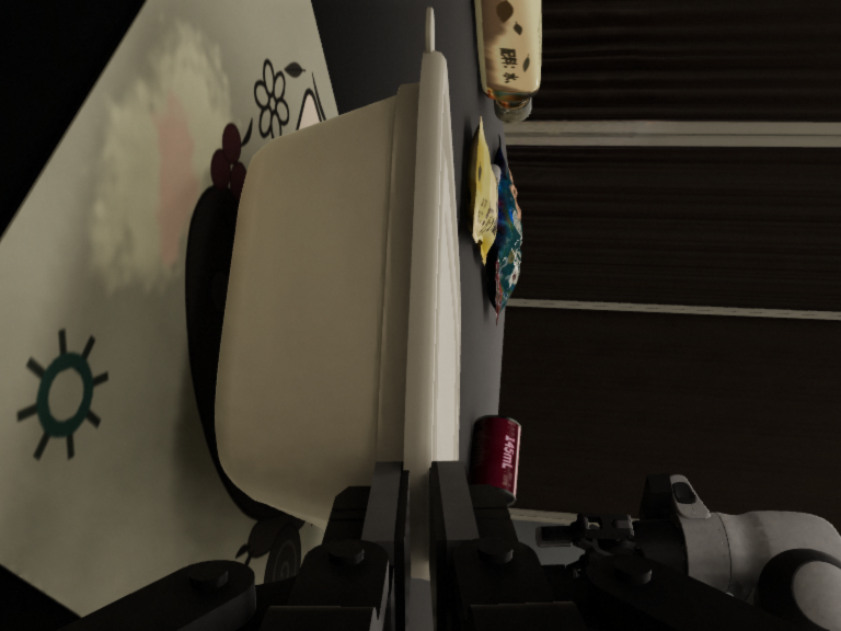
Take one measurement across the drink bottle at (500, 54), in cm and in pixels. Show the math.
Actual span: about 5.9 cm
Opposite edges: (478, 54), (540, 54)
Span in the image = 540 - 478 = 62 px
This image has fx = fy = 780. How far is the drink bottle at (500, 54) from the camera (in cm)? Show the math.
Depth = focal length * actual span / span in the image = 780 * 5.9 / 62 = 74.2 cm
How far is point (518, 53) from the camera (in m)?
0.739
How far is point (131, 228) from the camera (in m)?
0.166
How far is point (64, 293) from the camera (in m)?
0.144
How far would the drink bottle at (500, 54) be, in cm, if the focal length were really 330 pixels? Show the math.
Depth = focal length * actual span / span in the image = 330 * 5.9 / 62 = 31.4 cm
